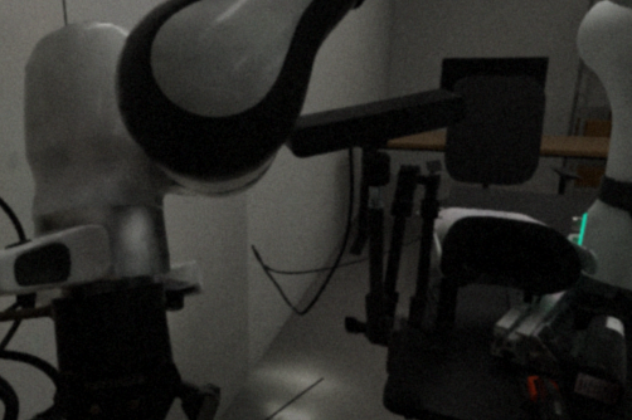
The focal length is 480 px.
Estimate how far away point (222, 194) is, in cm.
34.3
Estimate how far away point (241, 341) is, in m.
1.730
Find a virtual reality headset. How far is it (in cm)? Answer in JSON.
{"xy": [495, 258], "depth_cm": 66.0}
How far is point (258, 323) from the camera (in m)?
1.895
